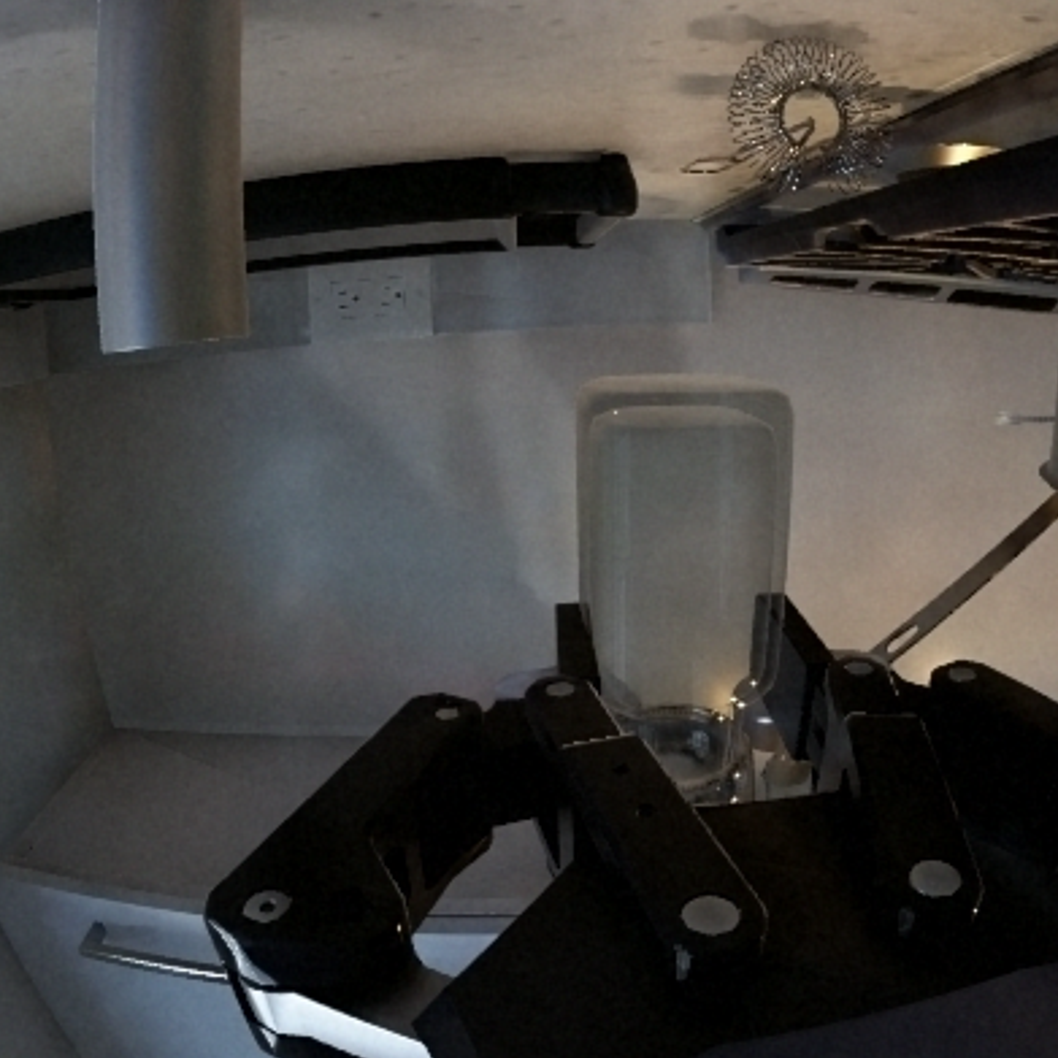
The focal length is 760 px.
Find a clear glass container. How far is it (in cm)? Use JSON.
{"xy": [713, 453], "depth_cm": 12.8}
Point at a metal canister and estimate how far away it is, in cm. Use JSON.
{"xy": [158, 33], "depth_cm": 11.1}
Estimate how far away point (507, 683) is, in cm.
13.5
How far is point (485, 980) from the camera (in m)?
0.07
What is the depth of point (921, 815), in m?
0.08
